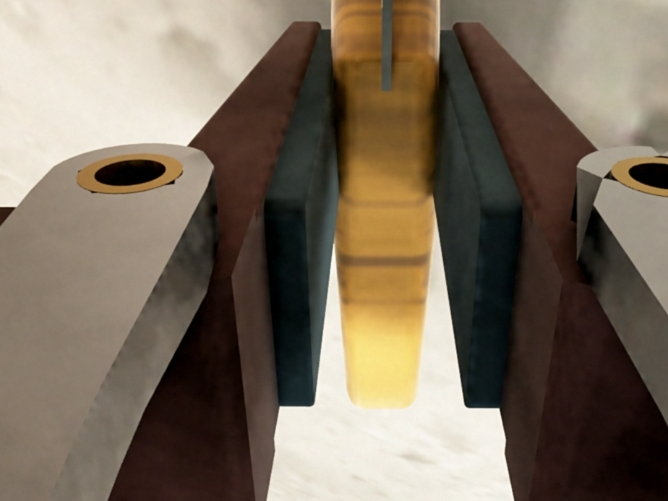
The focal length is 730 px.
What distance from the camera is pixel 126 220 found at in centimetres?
3.8

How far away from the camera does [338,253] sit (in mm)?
113

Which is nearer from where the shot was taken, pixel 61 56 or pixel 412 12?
pixel 412 12

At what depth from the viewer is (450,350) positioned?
220 mm

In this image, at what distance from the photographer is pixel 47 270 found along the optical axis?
34 millimetres

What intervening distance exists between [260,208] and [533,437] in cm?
2.5

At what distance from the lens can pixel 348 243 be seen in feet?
0.357

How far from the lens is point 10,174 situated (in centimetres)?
24.4

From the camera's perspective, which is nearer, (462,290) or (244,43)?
(462,290)

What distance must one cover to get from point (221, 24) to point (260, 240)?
4.76 inches

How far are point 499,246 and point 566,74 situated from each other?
9.4cm

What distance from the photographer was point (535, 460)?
4.7cm

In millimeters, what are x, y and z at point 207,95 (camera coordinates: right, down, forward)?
(-31, -38, 179)

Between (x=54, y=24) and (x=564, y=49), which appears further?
(x=54, y=24)

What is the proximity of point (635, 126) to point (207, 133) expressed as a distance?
0.335 feet

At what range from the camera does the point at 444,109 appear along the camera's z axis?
8.2cm

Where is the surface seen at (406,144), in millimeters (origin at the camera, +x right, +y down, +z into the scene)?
(9, -13, 88)
